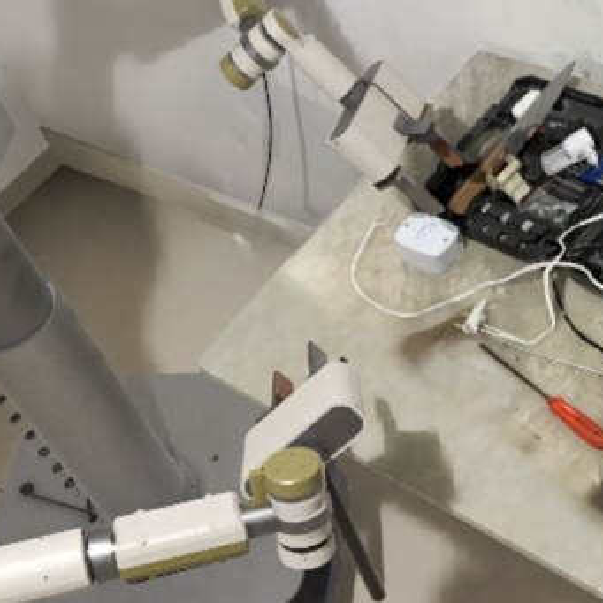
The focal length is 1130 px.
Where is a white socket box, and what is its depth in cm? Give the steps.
Position in the image: (441, 244)
Opposite edges: (398, 231), (460, 256)
Span in the image = sqrt((460 - 398)^2 + (256 - 231)^2) = 67 px
Actual span: about 9.6 cm
Distance from the camera = focal length * actual span / span in the image = 1130 * 9.6 / 67 = 161.9 cm
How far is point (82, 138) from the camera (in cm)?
316.5
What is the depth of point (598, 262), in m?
1.563
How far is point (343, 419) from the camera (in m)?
1.109
